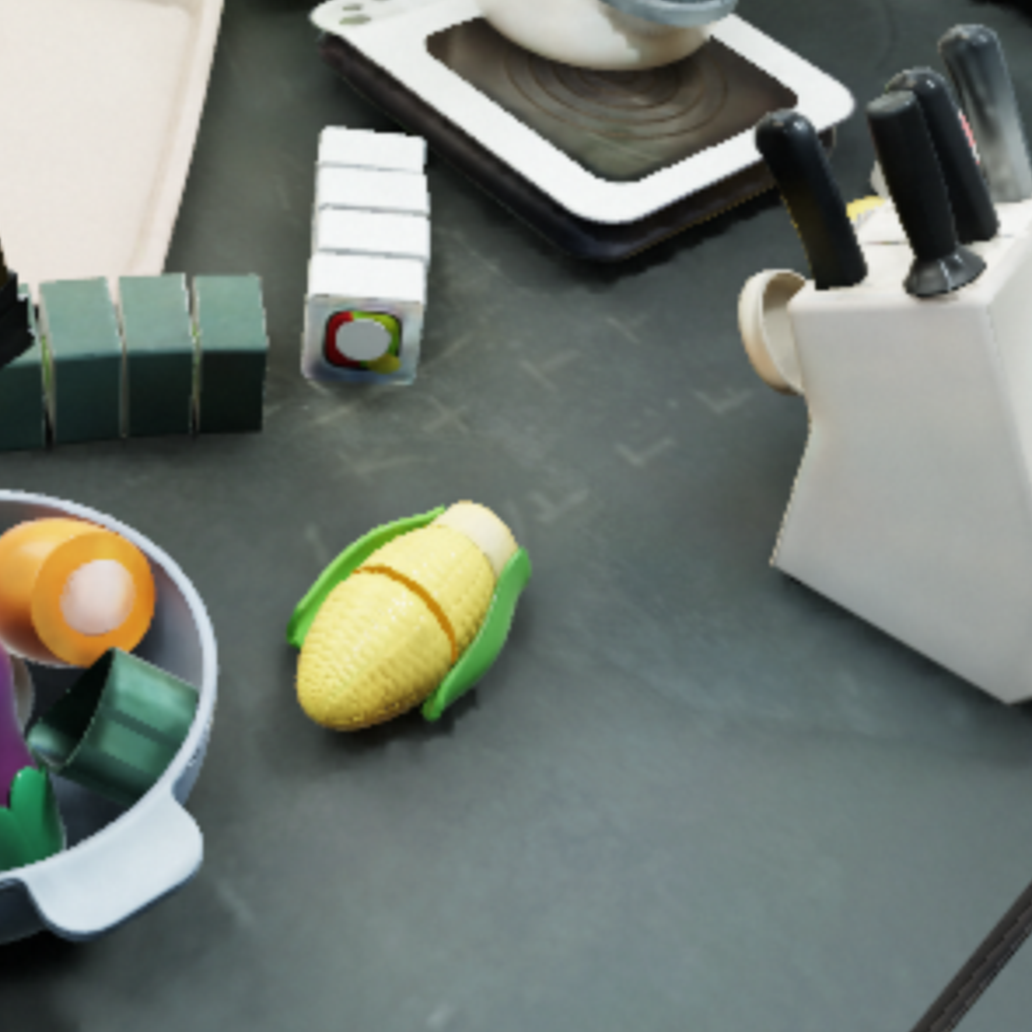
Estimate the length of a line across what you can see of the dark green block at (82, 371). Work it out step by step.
Physical size ≈ 4.9 cm
Edge pixels: (76, 280), (87, 440)
Size in pixels = √((87 − 76)² + (440 − 280)²) = 160 px
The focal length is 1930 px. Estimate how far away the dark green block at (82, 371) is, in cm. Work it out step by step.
Depth = focal length × physical size / size in pixels = 1930 × 4.9 / 160 = 59.1 cm
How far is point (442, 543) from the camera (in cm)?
54.3
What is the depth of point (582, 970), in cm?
49.2
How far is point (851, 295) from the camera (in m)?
0.543
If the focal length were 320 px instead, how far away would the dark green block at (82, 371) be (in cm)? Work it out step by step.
Depth = focal length × physical size / size in pixels = 320 × 4.9 / 160 = 9.8 cm
